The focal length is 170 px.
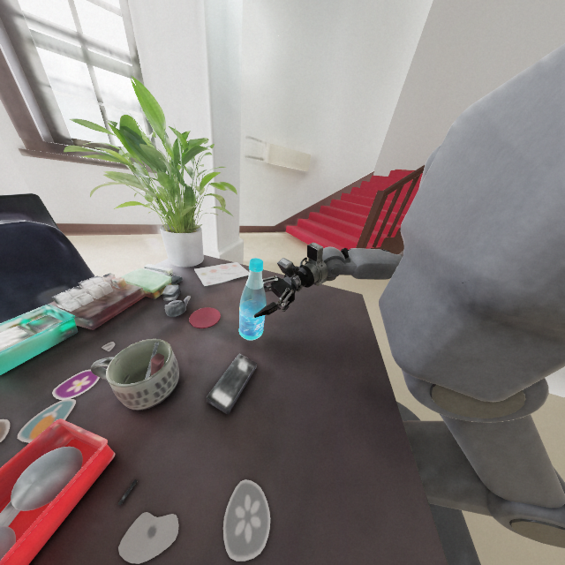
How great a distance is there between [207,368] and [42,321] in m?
0.397

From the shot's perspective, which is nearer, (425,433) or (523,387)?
(523,387)

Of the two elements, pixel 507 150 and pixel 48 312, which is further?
pixel 48 312

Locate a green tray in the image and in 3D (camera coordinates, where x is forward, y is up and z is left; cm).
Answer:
(7,357), at (33.4, -14.8, 54.1)

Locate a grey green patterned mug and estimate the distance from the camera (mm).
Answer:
(123, 372), 335 mm

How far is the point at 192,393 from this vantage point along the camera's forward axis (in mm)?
361

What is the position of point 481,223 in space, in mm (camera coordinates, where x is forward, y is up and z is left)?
(158, 55, -185)

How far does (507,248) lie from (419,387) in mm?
238

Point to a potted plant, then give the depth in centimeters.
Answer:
[176,231], 74.1 centimeters

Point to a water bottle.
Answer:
(247, 306)

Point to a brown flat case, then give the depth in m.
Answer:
[98,310], 0.456 m

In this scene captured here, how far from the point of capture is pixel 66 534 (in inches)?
8.35

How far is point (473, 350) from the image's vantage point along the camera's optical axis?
20.5 centimetres

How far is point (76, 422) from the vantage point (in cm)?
29.7

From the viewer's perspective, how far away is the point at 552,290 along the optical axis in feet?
0.403

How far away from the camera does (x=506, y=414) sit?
0.785 feet

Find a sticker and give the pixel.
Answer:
(237, 528)

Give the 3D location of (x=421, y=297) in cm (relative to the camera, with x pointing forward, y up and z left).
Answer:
(24.5, -2.2, -20.0)

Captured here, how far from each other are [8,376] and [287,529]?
1.907 ft

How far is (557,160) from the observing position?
115 mm

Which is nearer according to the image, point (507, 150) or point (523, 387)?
point (507, 150)

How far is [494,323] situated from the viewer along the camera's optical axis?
18.1 cm

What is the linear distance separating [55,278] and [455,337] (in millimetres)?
1194
